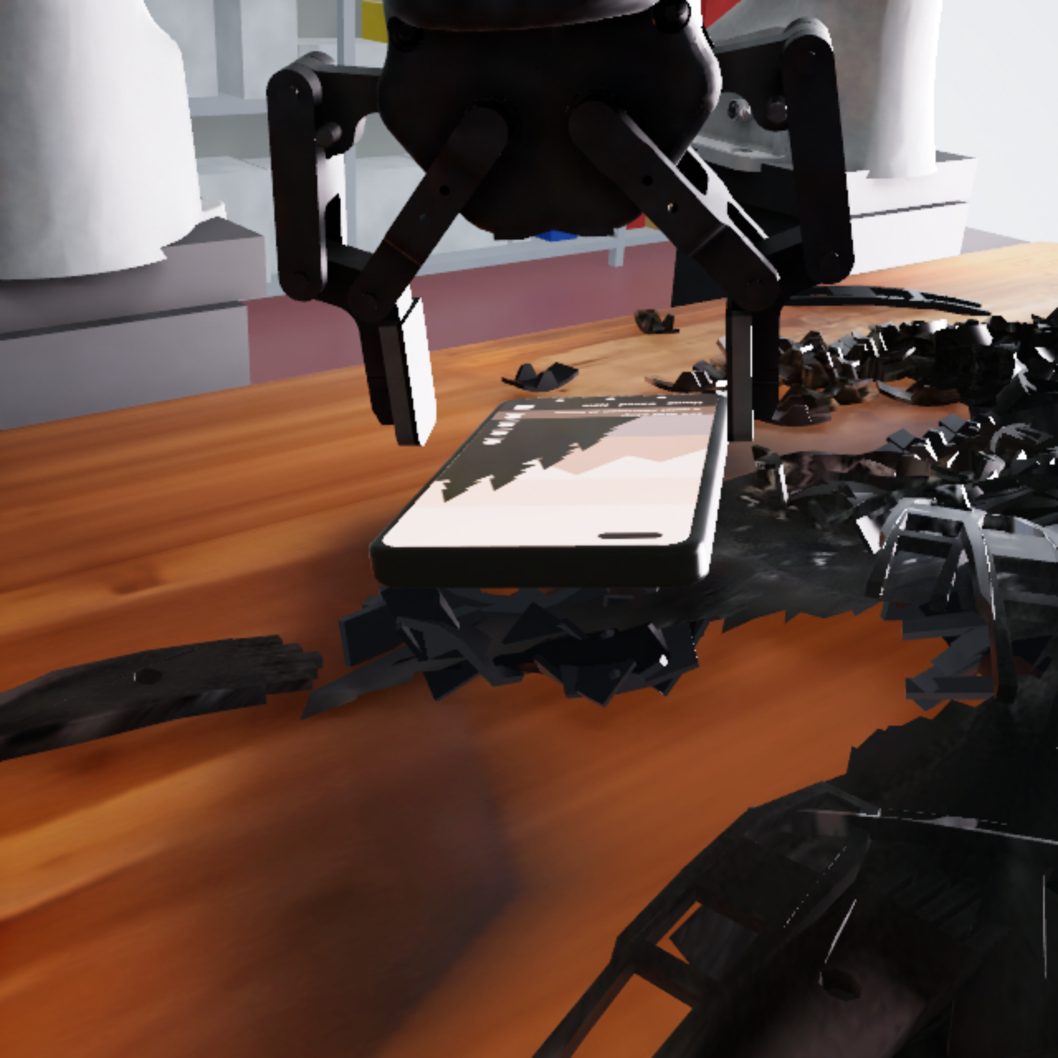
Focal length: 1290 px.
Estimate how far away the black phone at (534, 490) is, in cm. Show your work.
Real size ≈ 7.9 cm
Endpoints: (419, 490), (720, 490)
Apparent size = 720 - 419 = 301 px
Distance from the camera = focal length * real size / apparent size = 1290 * 7.9 / 301 = 33.9 cm
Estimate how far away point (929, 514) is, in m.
0.327
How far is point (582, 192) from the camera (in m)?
0.318
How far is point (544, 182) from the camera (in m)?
0.318
